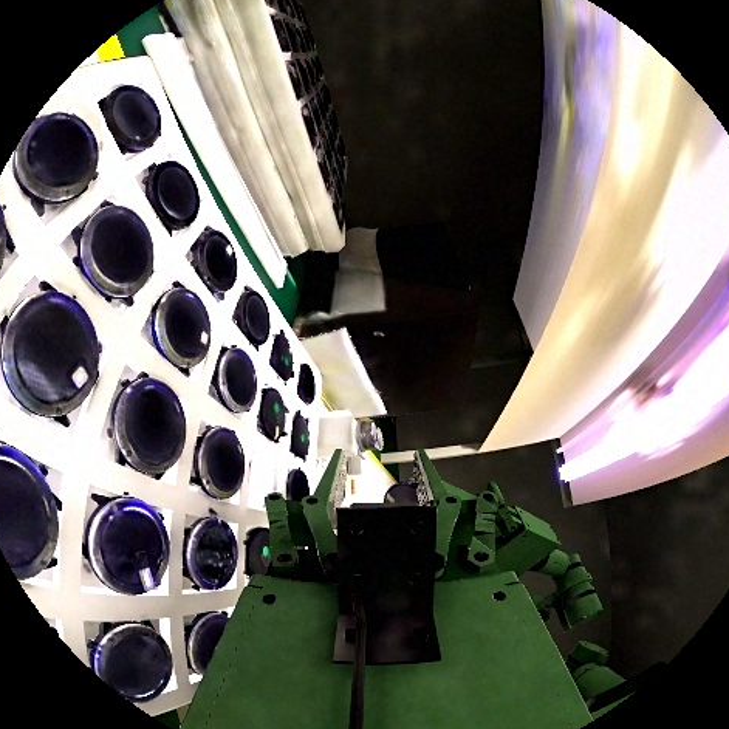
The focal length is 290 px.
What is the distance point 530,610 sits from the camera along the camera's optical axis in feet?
0.176

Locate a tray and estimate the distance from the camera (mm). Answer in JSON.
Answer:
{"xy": [265, 67], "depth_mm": 173}

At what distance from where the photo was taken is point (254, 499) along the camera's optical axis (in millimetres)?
217

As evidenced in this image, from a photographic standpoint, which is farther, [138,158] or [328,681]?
[138,158]

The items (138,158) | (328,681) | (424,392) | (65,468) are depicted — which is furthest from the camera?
(424,392)

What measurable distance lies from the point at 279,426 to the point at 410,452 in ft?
3.196

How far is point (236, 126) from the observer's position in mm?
233

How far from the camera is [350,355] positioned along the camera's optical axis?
46.7 centimetres

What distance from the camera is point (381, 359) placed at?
0.488m

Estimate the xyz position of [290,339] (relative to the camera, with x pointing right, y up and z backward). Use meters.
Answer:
(-0.083, 0.028, -0.317)

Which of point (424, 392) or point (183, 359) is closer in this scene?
point (183, 359)

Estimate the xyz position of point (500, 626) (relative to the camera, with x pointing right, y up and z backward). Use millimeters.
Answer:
(37, -75, -51)

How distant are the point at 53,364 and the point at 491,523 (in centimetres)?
19.6

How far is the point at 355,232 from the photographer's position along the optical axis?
589mm

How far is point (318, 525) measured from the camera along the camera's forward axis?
0.113 metres

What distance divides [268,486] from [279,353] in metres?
0.131

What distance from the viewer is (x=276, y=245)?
0.396 metres

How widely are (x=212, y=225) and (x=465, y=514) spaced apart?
0.259 metres
